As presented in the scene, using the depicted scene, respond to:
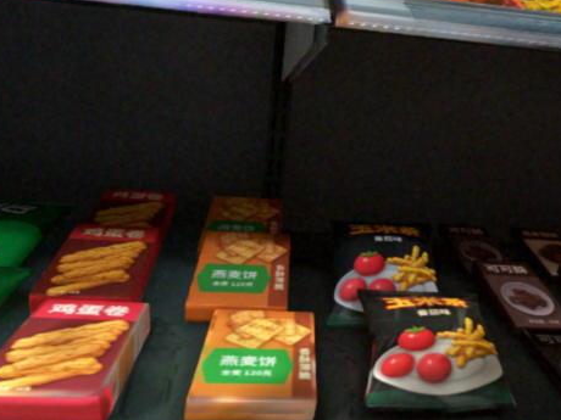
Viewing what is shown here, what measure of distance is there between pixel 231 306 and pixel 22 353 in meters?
0.18

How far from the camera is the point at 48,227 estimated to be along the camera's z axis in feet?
2.12

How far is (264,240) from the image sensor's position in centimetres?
64.7

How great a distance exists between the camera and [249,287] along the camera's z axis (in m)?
0.57

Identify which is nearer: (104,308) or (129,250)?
(104,308)

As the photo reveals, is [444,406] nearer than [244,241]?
Yes

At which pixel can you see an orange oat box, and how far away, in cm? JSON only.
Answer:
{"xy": [254, 266], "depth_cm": 60.2}

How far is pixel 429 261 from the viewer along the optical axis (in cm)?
62.1

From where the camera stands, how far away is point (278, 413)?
0.42 meters

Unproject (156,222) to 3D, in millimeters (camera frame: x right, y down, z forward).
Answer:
(-153, 15, 697)

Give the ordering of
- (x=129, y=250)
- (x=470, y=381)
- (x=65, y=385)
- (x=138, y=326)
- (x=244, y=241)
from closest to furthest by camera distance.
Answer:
(x=65, y=385) → (x=470, y=381) → (x=138, y=326) → (x=129, y=250) → (x=244, y=241)

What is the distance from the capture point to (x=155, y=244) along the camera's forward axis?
2.039 ft

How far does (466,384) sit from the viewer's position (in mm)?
443

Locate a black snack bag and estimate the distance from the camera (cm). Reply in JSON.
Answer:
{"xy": [431, 354], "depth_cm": 45.5}

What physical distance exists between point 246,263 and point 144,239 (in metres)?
0.12

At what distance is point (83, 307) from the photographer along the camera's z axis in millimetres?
510

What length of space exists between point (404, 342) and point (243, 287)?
0.581 feet

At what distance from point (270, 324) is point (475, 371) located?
0.608 feet

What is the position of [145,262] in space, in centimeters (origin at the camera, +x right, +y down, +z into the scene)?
(-13.8, 5.4, 58.0)
